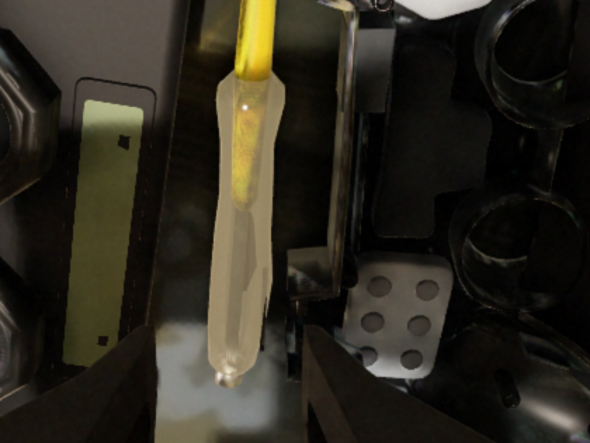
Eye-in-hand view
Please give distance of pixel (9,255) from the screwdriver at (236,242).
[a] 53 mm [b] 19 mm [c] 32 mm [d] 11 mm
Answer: a
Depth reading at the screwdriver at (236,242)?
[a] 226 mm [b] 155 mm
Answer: a
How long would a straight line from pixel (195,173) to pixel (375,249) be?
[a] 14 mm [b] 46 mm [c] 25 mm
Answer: b
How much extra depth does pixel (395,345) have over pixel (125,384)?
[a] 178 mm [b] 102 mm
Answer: b
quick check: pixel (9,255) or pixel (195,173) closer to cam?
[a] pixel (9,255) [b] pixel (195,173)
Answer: a
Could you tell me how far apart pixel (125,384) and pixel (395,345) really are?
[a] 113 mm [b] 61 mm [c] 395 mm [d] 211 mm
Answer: a
